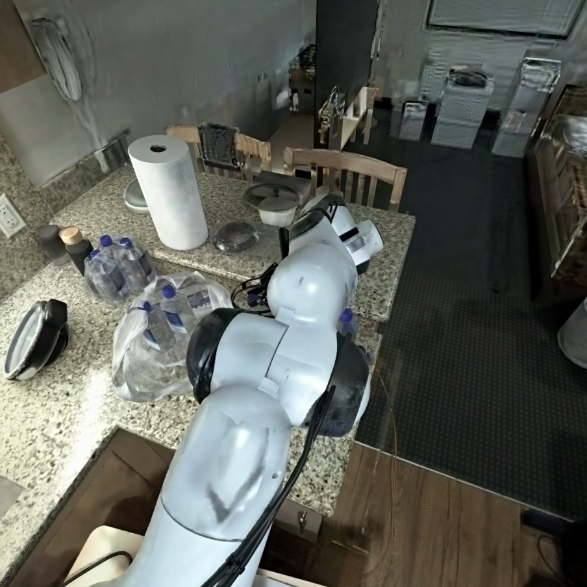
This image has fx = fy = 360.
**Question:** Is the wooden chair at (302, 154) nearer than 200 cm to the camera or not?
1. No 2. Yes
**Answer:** 2. Yes

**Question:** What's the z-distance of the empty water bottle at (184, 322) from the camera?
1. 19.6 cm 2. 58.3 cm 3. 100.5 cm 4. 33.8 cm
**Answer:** 3. 100.5 cm

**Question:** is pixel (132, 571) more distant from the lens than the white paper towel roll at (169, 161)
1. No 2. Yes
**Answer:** 1. No

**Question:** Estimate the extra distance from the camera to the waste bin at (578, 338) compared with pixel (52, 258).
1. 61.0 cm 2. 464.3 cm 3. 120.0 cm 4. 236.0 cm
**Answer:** 1. 61.0 cm

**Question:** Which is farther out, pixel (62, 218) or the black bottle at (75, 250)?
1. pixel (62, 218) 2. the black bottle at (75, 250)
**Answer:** 1. pixel (62, 218)

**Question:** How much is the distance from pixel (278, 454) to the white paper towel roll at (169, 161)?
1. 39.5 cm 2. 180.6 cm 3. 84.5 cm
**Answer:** 3. 84.5 cm

